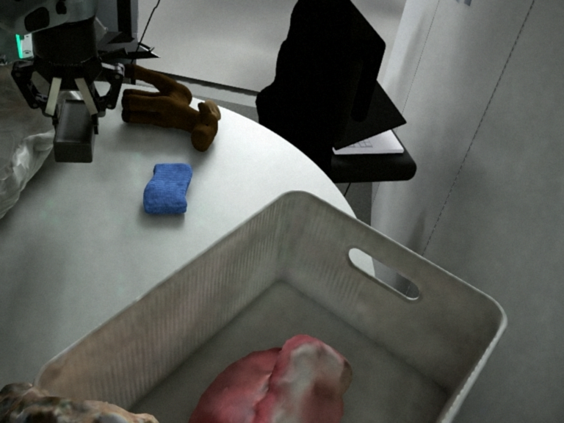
Q: From where this photo was taken, how far away is the spot at <297, 114> in centimetres?
A: 144.0 centimetres
Q: How far is the brown plush toy located at <170, 93> from where the picture was taken in centimetres?
A: 102.1 centimetres
Q: Who's closer to the camera, the dark rectangular block located at <76, 124> or the spot at <33, 333>?
A: the spot at <33, 333>
Q: distance from the dark rectangular block located at <76, 124> to the brown plush toy located at <170, 93> in centimetres?
A: 27.2 centimetres
Q: How much further away from here is the spot at <477, 285> than the spot at <365, 375> in centimetres?
A: 36.2 centimetres
Q: Find the depth of the spot at <515, 264>. Give it in centimetres.
A: 89.1 centimetres
